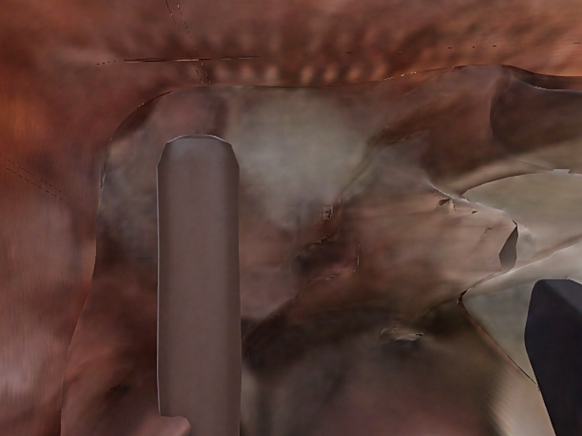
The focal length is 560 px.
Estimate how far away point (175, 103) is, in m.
0.180
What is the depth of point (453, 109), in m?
0.178
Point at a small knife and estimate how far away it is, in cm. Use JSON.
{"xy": [213, 205], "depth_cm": 13.3}
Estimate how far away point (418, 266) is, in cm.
15.5
